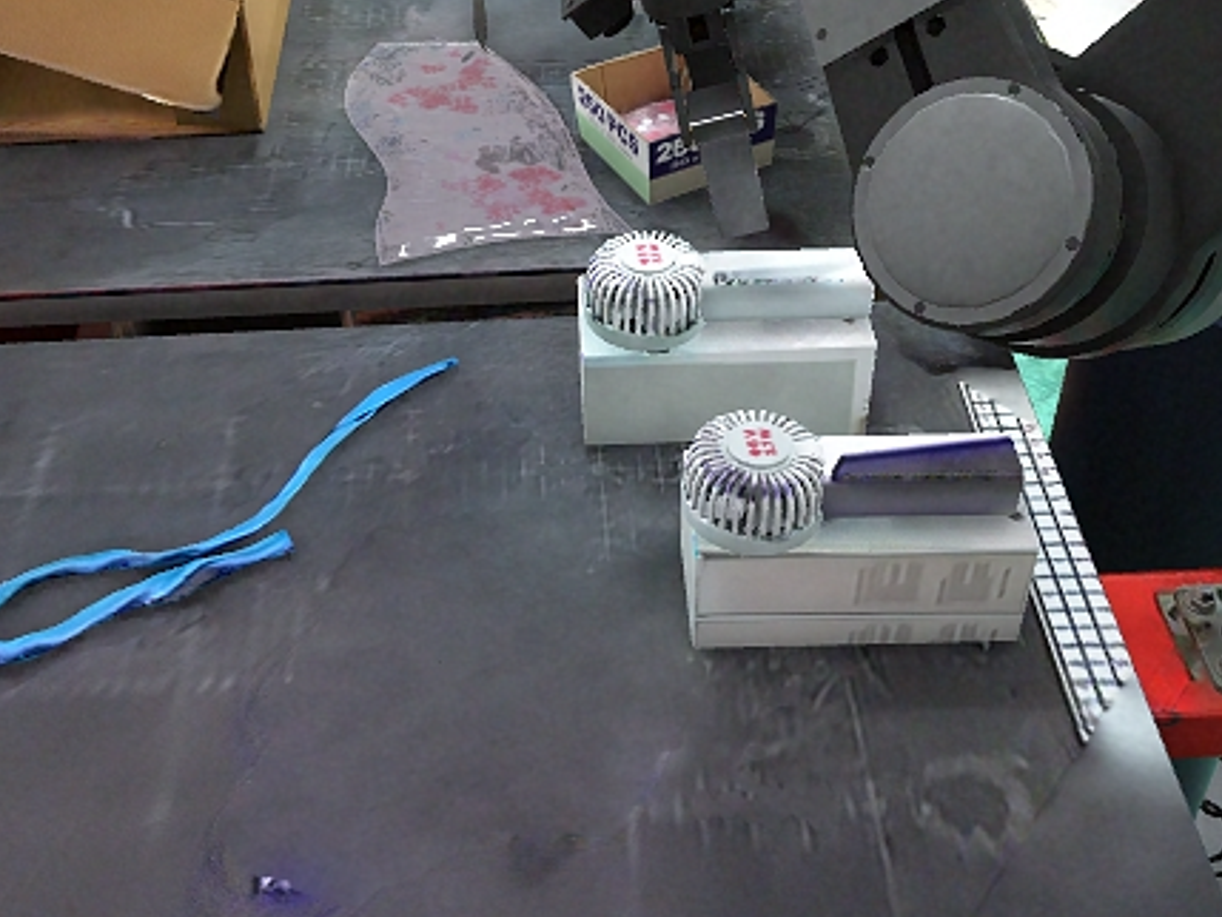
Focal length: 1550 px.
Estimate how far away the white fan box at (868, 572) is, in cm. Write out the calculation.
Real size ≈ 14.7 cm
Endpoints: (684, 580), (1036, 565)
Apparent size = √((1036 − 684)² + (580 − 565)²) = 352 px
Depth = focal length × real size / apparent size = 1550 × 14.7 / 352 = 64.7 cm
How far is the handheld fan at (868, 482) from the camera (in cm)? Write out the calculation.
Real size ≈ 14.0 cm
Endpoints: (681, 482), (1022, 482)
Apparent size = 1022 − 681 = 341 px
Depth = focal length × real size / apparent size = 1550 × 14.0 / 341 = 63.6 cm
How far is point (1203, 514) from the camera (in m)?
1.007
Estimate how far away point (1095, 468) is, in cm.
104.6
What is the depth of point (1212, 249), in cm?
45.7
